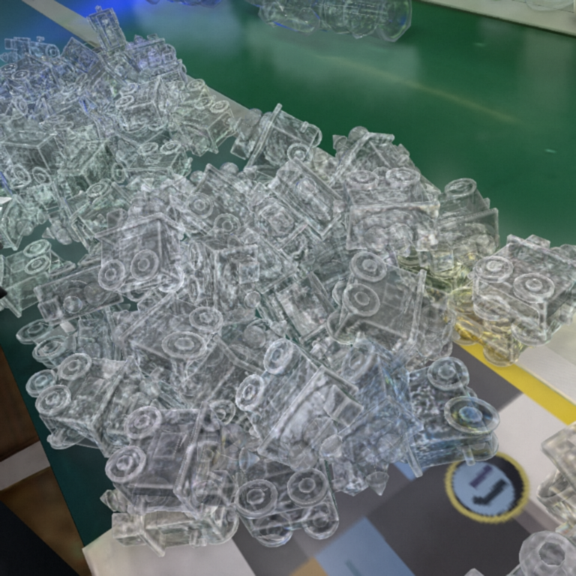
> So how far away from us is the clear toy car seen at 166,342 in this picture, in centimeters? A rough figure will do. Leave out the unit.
39
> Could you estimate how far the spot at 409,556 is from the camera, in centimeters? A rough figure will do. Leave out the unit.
33
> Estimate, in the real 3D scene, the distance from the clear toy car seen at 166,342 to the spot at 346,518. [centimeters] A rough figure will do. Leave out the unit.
14
